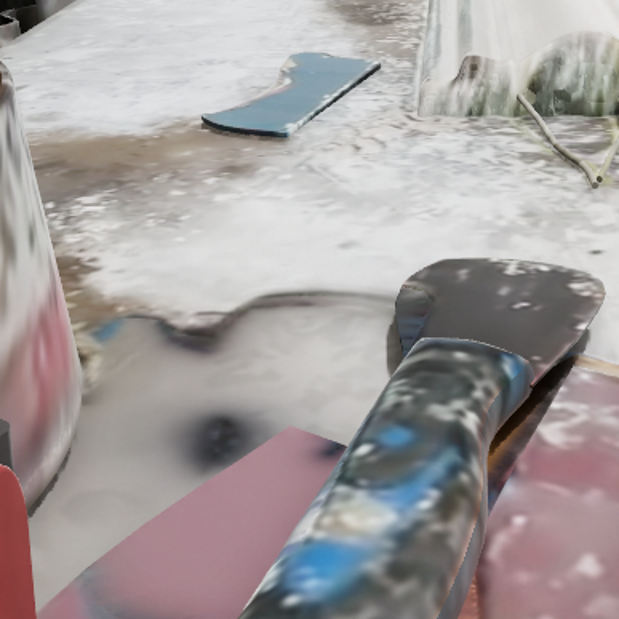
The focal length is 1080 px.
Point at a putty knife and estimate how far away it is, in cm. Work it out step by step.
Pixel: (416, 533)
Endpoints: (310, 503), (470, 585)
Size in the image = sqrt((470 - 310)^2 + (585 - 503)^2) = 180 px
True size: about 3.0 cm
Depth = focal length * true size / size in the image = 1080 * 3.0 / 180 = 18.0 cm
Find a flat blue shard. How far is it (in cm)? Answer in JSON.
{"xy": [303, 93], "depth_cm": 47.4}
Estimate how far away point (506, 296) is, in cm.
26.6
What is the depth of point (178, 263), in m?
0.32
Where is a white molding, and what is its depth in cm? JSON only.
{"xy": [491, 2], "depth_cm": 54.0}
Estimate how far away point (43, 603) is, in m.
0.19
